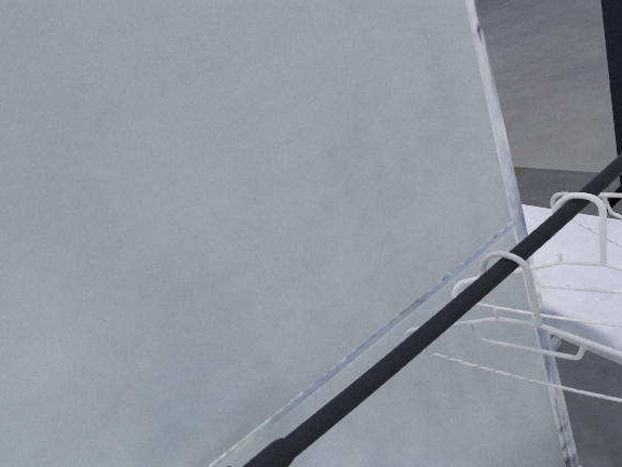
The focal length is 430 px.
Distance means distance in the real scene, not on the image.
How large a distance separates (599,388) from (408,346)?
6.065 ft

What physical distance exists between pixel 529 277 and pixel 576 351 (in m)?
1.887

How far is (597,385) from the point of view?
1.765m

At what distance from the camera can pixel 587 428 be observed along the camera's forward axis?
1.640 metres

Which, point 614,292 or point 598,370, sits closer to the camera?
point 614,292

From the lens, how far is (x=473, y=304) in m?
0.426

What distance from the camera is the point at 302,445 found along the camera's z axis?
0.366 meters

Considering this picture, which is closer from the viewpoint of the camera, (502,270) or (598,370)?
(502,270)

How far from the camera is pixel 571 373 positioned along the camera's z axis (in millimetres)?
1862

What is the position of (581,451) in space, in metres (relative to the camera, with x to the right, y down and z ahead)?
(1.042, 0.834, 1.583)

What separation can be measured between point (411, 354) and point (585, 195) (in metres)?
0.277

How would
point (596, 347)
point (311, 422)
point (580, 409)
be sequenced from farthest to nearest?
point (580, 409) > point (596, 347) > point (311, 422)

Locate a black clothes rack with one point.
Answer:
[343, 405]

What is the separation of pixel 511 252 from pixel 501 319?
0.319 ft

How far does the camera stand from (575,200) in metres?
0.480

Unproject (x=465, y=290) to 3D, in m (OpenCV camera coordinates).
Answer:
(0.161, 0.058, 0.432)

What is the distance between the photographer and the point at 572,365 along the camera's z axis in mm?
1890

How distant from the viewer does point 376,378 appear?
0.389 metres
